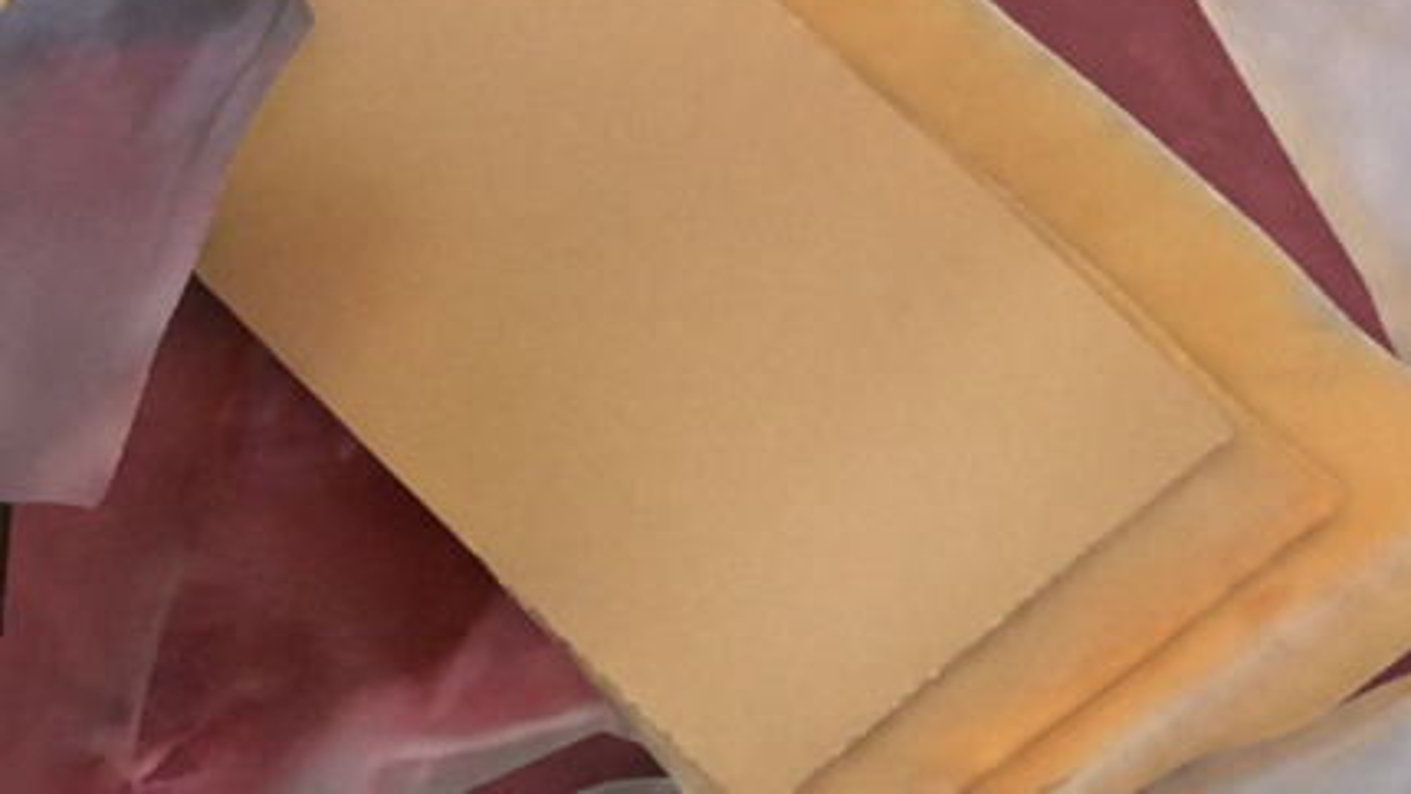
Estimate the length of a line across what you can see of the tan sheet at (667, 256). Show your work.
Real size ≈ 27.3 cm
Opposite edges: (429, 505), (848, 69)
Size in the image = sqrt((848 - 429)^2 + (505 - 69)^2) = 605 px
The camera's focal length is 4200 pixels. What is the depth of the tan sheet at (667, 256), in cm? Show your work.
Distance = focal length * real size / size in the image = 4200 * 27.3 / 605 = 189.5 cm
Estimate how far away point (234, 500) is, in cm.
184.1
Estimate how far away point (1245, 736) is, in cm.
166.6
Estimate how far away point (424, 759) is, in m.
1.731
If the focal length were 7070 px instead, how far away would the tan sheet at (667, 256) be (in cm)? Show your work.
Distance = focal length * real size / size in the image = 7070 * 27.3 / 605 = 319.0 cm
